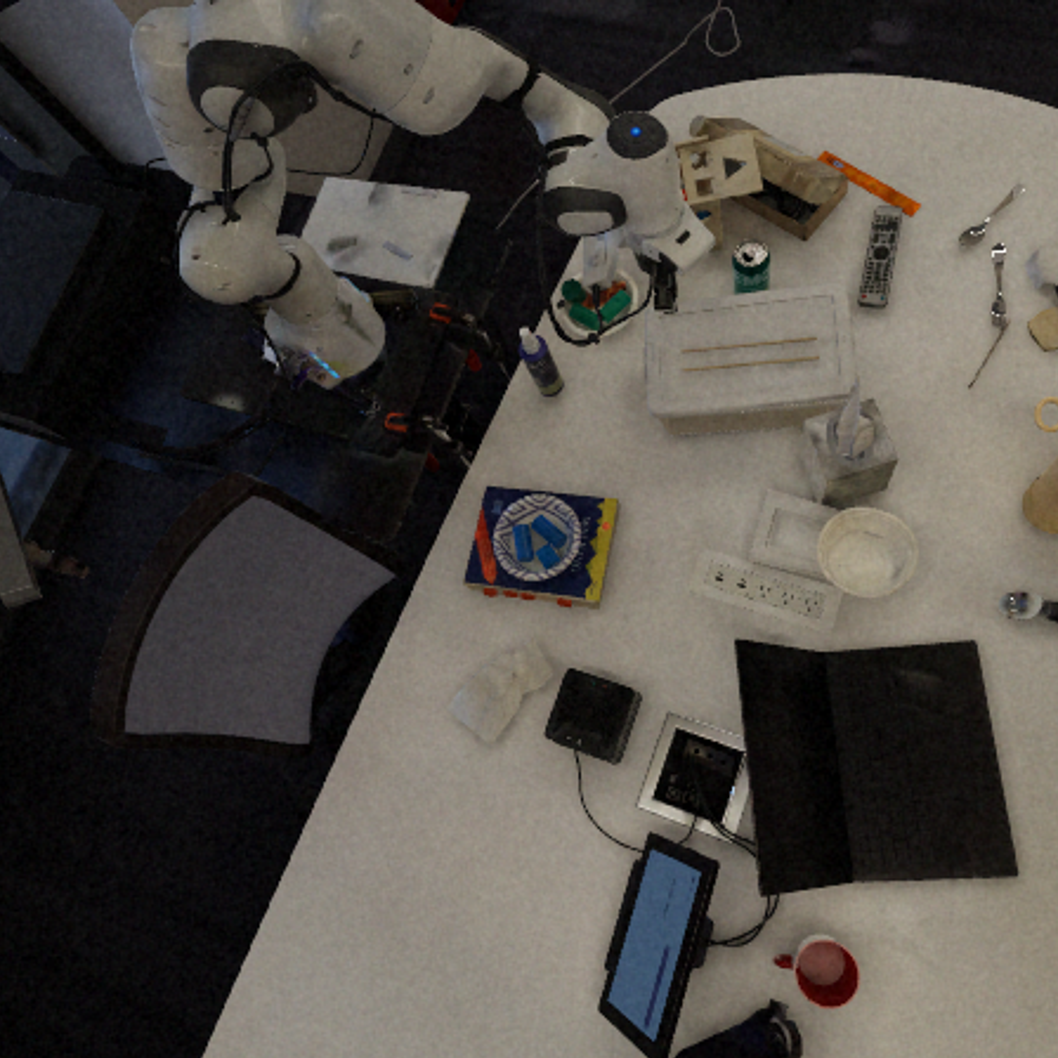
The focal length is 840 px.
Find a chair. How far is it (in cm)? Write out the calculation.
Location: (230, 678)
Edge pixels: (197, 748), (308, 505)
Apparent size = sqrt((308 - 197)^2 + (748 - 505)^2) = 267 px
Actual size ≈ 44.2 cm
Distance = focal length * actual size / apparent size = 840 * 44.2 / 267 = 139.1 cm
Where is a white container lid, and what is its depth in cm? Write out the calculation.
Location: (728, 317)
Edge pixels: (645, 364), (854, 338)
Apparent size = sqrt((854 - 645)^2 + (364 - 338)^2) = 211 px
Actual size ≈ 33.6 cm
Distance = focal length * actual size / apparent size = 840 * 33.6 / 211 = 133.8 cm
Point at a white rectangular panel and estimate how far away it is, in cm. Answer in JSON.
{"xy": [364, 246], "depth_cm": 155.1}
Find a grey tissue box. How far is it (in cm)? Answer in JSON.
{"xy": [839, 468], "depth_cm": 129.5}
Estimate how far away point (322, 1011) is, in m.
1.343
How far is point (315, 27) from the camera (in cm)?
80.9
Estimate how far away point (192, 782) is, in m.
2.303
